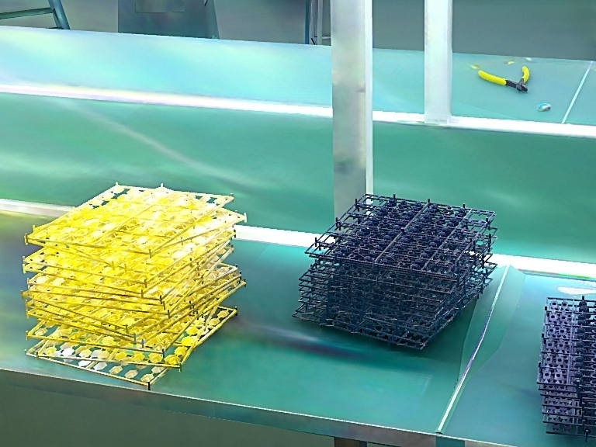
Prompt: I'd like to know which is nearer the camera: pixel (497, 307) or the dark plastic runner at (577, 359).
Response: dark plastic runner at (577, 359)

Prompt: Work out how far pixel (216, 287) is from the camera's viewpoint. In feet, please. Digits only.
Response: 5.0

Prompt: What is the distance between the yellow runner at (135, 218) and the dark plastic runner at (577, 359), measured point to point (feet)? Digits only.
Response: 1.8

